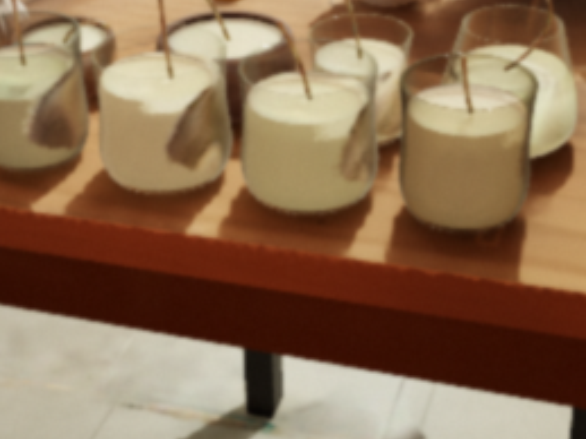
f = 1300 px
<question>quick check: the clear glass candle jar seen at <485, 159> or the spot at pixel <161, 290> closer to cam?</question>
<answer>The clear glass candle jar seen at <485, 159>, it seems.</answer>
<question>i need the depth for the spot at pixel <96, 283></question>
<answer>That's 834 millimetres.</answer>
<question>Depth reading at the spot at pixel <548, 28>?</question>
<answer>I'd say 785 millimetres.</answer>
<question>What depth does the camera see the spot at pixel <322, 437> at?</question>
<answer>Maybe 1804 millimetres.</answer>
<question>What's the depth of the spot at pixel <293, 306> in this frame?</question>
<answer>Its depth is about 796 millimetres.</answer>
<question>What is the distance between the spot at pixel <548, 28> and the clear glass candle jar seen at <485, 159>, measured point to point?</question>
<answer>Roughly 135 millimetres in a straight line.</answer>
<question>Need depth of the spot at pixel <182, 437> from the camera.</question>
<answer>Close to 1807 millimetres.</answer>
